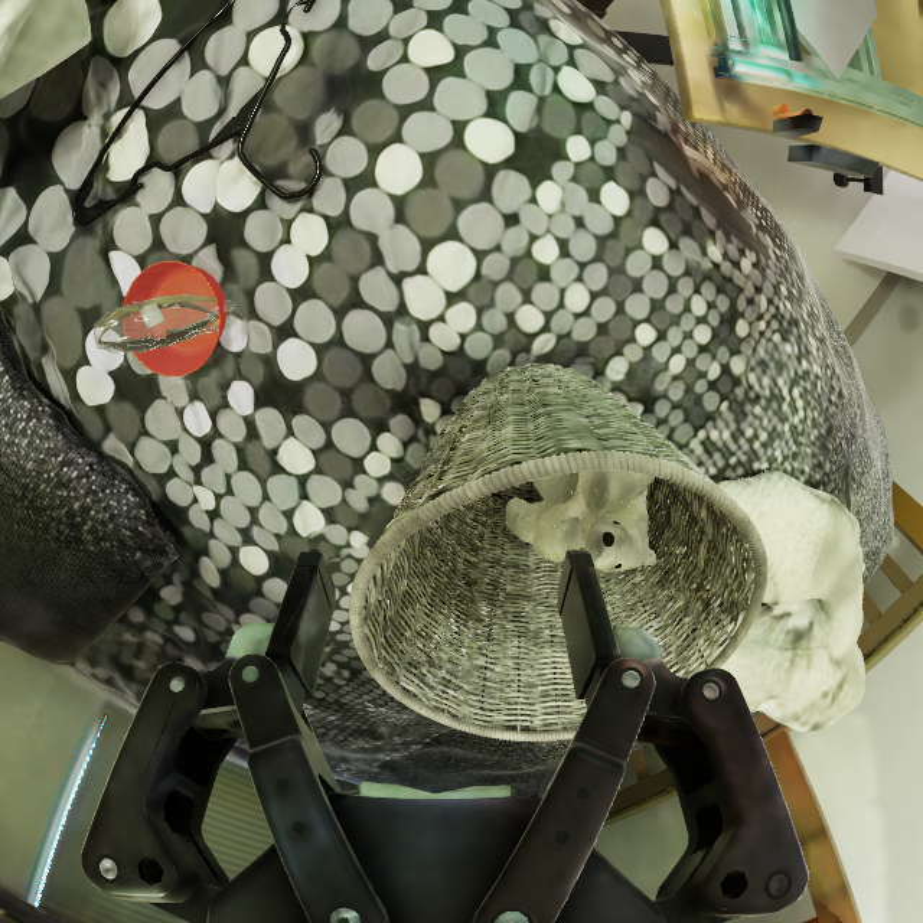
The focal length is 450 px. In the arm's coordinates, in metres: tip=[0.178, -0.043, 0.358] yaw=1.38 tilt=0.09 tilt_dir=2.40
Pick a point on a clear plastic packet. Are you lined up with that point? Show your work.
Clear plastic packet: pixel (191, 315)
Where the gripper would land: (440, 322)
Gap right in the picture: about -0.247 m
Gap up in the picture: about 0.030 m
Picture right, in the arm's axes = (cos(yaw), sin(yaw)) = (cos(1.38), sin(1.38)) = (0.190, 0.982)
Picture up, in the arm's axes = (-sin(yaw), cos(yaw)) = (-0.982, 0.190)
Move = gap right * picture right + gap up * picture up = -0.247 * (0.190, 0.982) + 0.030 * (-0.982, 0.190) = (-0.076, -0.237) m
Target = tip + move = (0.178, -0.043) + (-0.076, -0.237) = (0.102, -0.280) m
Distance to move = sqrt((-0.076)^2 + (-0.237)^2) = 0.249 m
Lined up (within 0.02 m)? 0.249 >= 0.02, so no
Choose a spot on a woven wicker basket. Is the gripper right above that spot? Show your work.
Woven wicker basket: pixel (544, 417)
Where the gripper would land: (440, 322)
Gap right in the picture: about 0.058 m
Gap up in the picture: about -0.013 m
Picture right, in the arm's axes = (cos(yaw), sin(yaw)) = (cos(1.38), sin(1.38)) = (0.190, 0.982)
Picture up, in the arm's axes = (-sin(yaw), cos(yaw)) = (-0.982, 0.190)
Move = gap right * picture right + gap up * picture up = 0.058 * (0.190, 0.982) + (-0.013) * (-0.982, 0.190) = (0.024, 0.054) m
Target = tip + move = (0.178, -0.043) + (0.024, 0.054) = (0.202, 0.011) m
Distance to move = sqrt(0.024^2 + 0.054^2) = 0.059 m
Lined up (within 0.02 m)? 0.059 >= 0.02, so no
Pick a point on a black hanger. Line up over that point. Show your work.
Black hanger: pixel (243, 126)
Where the gripper would land: (440, 322)
Gap right in the picture: about -0.181 m
Gap up in the picture: about 0.208 m
Picture right, in the arm's axes = (cos(yaw), sin(yaw)) = (cos(1.38), sin(1.38)) = (0.190, 0.982)
Picture up, in the arm's axes = (-sin(yaw), cos(yaw)) = (-0.982, 0.190)
Move = gap right * picture right + gap up * picture up = -0.181 * (0.190, 0.982) + 0.208 * (-0.982, 0.190) = (-0.239, -0.138) m
Target = tip + move = (0.178, -0.043) + (-0.239, -0.138) = (-0.061, -0.181) m
Distance to move = sqrt((-0.239)^2 + (-0.138)^2) = 0.276 m
Lined up before the move (within 0.02 m)? 0.276 >= 0.02, so no
